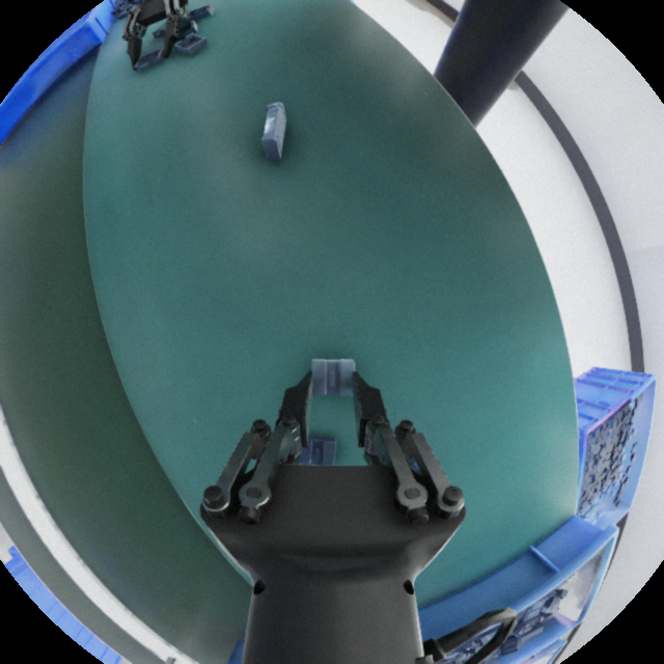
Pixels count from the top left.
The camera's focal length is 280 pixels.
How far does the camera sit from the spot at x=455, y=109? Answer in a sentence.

The camera is 205 millimetres from the spot at x=455, y=109.

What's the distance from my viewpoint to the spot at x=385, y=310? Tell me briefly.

Around 211 millimetres.

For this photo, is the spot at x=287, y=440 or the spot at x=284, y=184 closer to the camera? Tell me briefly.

Should be the spot at x=287, y=440.

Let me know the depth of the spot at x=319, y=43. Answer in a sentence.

That's 200 millimetres.

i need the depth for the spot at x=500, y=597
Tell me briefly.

Roughly 178 millimetres from the viewpoint.

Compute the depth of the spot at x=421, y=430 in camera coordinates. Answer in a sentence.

That's 215 millimetres.

